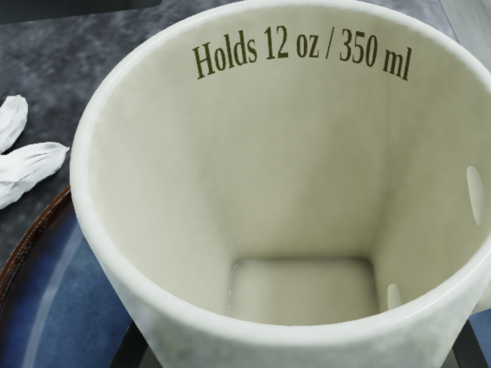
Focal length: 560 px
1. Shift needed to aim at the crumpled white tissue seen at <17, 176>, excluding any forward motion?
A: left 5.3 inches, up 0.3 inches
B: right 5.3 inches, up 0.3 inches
A
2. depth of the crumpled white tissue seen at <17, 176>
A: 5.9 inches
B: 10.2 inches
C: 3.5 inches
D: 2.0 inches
B
